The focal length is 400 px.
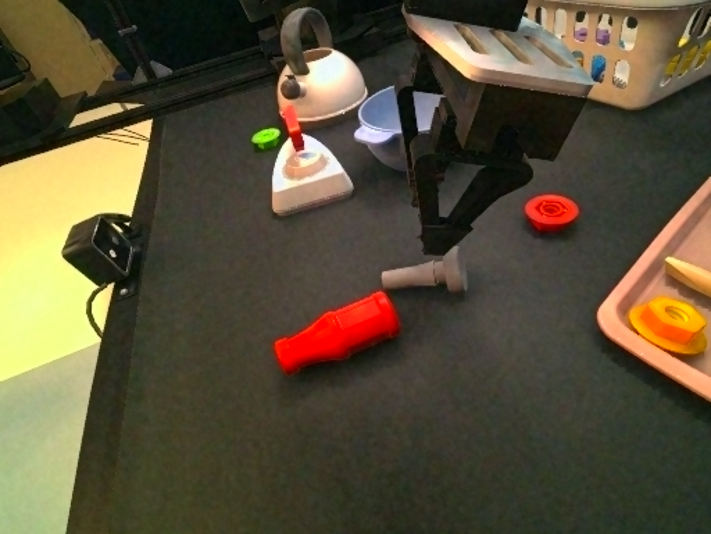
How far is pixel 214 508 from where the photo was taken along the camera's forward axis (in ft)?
0.668

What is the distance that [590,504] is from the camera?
0.575 ft

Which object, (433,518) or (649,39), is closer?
(433,518)

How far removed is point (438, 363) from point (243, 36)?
84.0 centimetres

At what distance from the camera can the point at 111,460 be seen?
23.4 centimetres

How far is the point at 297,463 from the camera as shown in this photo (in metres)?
0.212

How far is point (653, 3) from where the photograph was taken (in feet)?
1.038

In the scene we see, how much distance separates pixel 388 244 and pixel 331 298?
0.069m

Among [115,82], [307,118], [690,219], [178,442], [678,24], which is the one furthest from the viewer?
[115,82]

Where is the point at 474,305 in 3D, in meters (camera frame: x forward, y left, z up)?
(0.265, -0.079, -0.026)

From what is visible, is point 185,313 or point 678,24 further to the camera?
point 678,24

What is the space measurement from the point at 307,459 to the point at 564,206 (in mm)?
252

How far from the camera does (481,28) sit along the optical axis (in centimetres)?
16.3

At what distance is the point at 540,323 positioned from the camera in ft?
0.806

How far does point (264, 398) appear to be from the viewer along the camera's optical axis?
244 mm

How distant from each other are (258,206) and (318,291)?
5.85 inches

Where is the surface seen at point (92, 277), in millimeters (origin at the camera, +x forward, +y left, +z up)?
(336, 223, -9)
